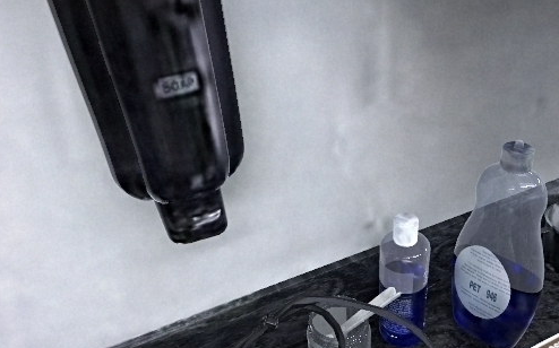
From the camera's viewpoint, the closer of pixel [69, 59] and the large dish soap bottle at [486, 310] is pixel [69, 59].
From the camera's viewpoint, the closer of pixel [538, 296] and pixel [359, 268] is pixel [538, 296].
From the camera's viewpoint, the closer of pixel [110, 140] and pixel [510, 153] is pixel [110, 140].
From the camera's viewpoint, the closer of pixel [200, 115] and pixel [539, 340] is pixel [200, 115].
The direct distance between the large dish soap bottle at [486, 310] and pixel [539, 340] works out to 3.7 in.
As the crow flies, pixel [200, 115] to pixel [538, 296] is 16.9 in.
